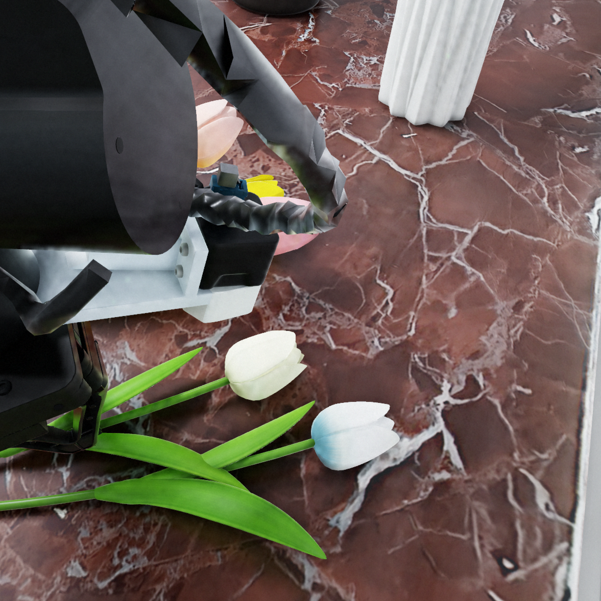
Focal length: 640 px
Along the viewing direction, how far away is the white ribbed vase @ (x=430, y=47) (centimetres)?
47.5 cm
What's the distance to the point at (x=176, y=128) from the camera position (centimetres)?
16.5 cm
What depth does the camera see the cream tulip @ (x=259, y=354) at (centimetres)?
33.4 cm
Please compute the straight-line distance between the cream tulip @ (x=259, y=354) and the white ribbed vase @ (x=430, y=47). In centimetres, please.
28.4 cm
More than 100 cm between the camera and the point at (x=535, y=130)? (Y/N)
N
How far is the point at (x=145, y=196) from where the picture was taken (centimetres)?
14.8 cm
